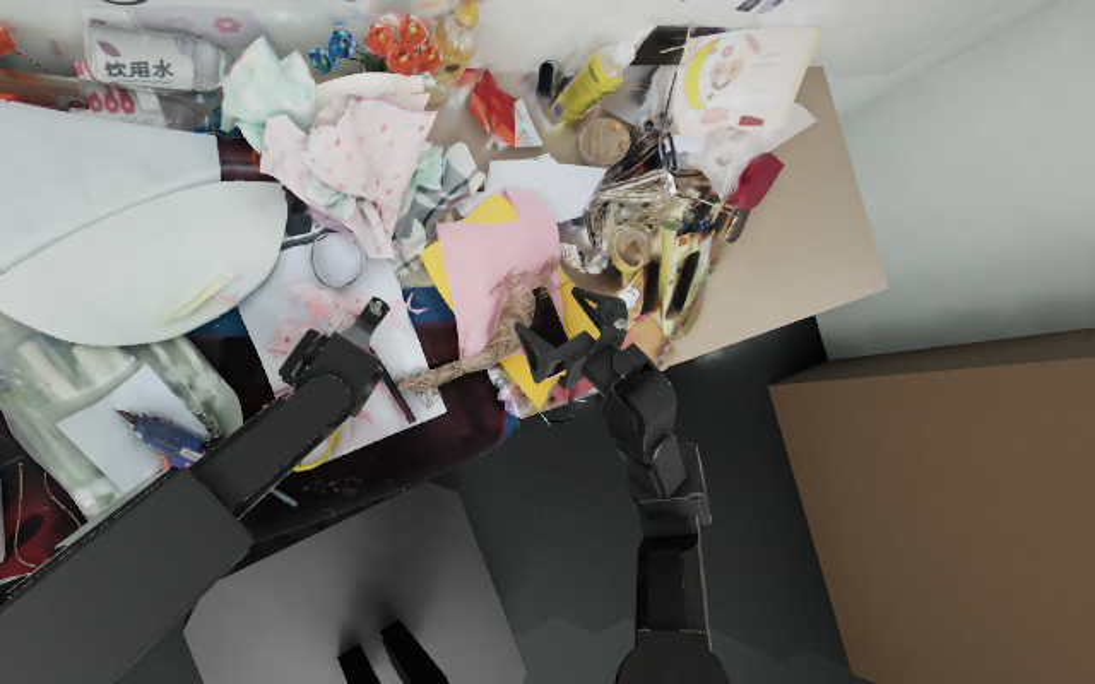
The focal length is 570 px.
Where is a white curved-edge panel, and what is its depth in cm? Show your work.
Position in the image: (168, 245)
Edge pixels: (125, 210), (176, 336)
Size in the image = sqrt((176 - 125)^2 + (336 - 210)^2) = 136 px
Real size ≈ 16.3 cm
Distance from the camera = focal length * real size / size in the image = 570 * 16.3 / 136 = 68.3 cm
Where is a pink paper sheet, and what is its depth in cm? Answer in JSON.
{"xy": [483, 257], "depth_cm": 91.8}
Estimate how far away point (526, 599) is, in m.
1.702
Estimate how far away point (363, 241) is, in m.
0.788
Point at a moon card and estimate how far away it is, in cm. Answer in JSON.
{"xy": [709, 65], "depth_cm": 112.3}
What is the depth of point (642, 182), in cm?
112.2
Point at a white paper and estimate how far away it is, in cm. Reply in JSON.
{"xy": [139, 394], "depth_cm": 66.1}
